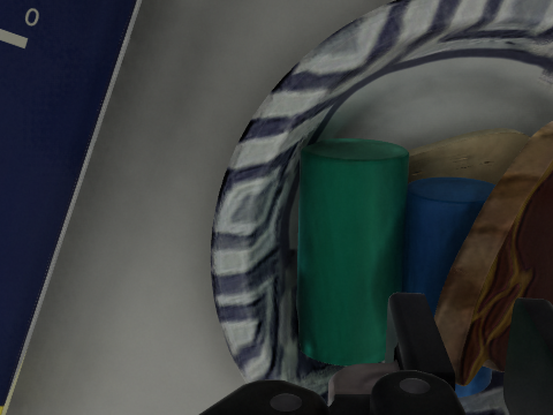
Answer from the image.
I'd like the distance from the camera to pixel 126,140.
25.7 centimeters
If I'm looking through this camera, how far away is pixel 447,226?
23.5 centimeters
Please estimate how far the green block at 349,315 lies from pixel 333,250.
1.9 centimeters
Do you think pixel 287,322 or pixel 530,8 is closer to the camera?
Pixel 530,8
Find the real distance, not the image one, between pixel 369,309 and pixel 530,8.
9.1 centimeters
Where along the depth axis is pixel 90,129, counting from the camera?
21.3 centimeters
